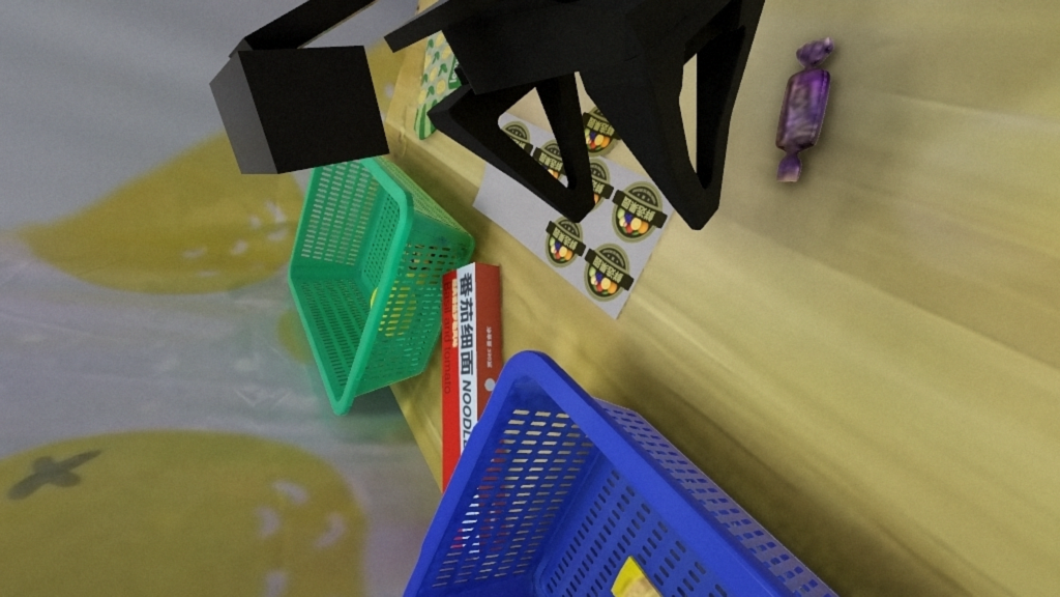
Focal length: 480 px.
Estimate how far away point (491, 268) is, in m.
0.491
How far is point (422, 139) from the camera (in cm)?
66.4
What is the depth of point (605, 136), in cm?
40.1
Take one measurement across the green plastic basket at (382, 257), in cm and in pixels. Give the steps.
Physical size ≈ 31.4 cm
Edges: (342, 415), (402, 170)
Size in the image = sqrt((402 - 342)^2 + (415 - 170)^2) = 252 px
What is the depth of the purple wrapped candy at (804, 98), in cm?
26.8
